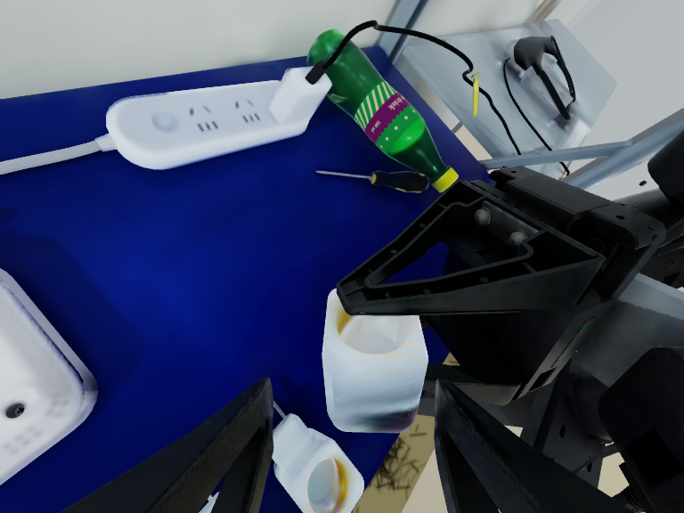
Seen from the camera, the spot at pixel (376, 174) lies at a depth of 0.33 m.
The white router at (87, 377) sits 0.16 m from the camera.
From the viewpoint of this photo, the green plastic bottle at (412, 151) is 0.34 m away.
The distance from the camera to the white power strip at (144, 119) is 0.22 m.
